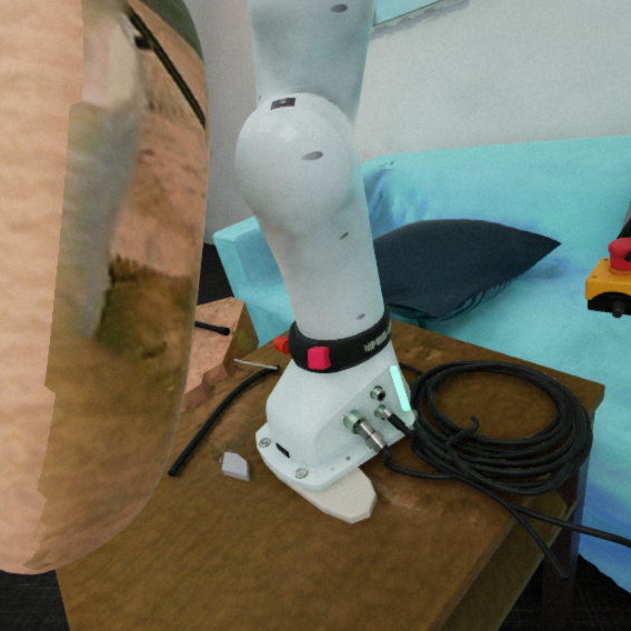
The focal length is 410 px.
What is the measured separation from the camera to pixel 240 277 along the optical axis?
53.52 inches

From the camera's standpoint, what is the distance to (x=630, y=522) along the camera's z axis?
24.42 inches

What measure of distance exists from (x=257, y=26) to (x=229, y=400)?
19.52 inches

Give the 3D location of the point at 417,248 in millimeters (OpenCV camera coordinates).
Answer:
(239, -158, 967)

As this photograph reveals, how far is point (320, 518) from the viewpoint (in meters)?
0.446

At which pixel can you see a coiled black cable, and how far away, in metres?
(580, 437), 0.433 metres

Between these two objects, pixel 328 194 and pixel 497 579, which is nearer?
pixel 328 194

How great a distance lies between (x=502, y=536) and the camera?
39.8cm

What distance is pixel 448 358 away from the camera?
2.078 ft

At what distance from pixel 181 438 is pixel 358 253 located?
400mm

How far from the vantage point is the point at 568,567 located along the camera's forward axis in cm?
66.1

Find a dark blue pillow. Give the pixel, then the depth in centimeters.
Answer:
(440, 249), 94.0 centimeters

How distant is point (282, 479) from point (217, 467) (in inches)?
4.22

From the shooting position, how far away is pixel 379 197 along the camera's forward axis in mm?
1493

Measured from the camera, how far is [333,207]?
1.105ft

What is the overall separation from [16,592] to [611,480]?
1.443m

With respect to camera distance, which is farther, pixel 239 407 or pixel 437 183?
pixel 437 183

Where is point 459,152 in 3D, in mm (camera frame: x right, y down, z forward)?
(503, -569, 1440)

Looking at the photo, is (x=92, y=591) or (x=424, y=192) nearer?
(x=92, y=591)
